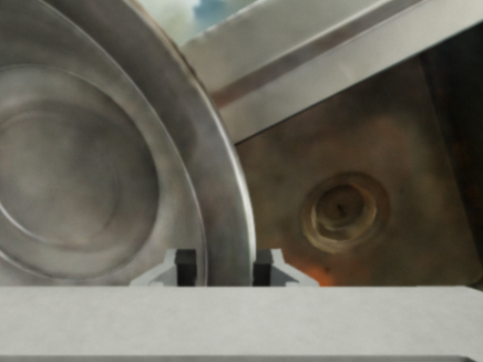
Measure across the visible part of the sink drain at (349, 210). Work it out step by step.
Actual span: about 8.3 cm
Opposite edges: (312, 220), (375, 204)
Span in the image = sqrt((375 - 312)^2 + (220 - 204)^2) = 65 px
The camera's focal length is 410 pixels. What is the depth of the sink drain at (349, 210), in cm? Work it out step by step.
Depth = focal length * actual span / span in the image = 410 * 8.3 / 65 = 52.4 cm
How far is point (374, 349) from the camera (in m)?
0.12
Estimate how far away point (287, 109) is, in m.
0.29
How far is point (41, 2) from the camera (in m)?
0.16
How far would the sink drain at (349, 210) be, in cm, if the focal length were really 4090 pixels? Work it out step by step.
Depth = focal length * actual span / span in the image = 4090 * 8.3 / 65 = 522.3 cm
